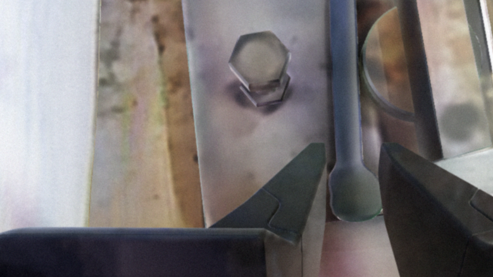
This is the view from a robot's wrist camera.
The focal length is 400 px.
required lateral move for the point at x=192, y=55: left
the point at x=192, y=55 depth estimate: 0.137 meters
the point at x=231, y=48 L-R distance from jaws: left 0.039 meters
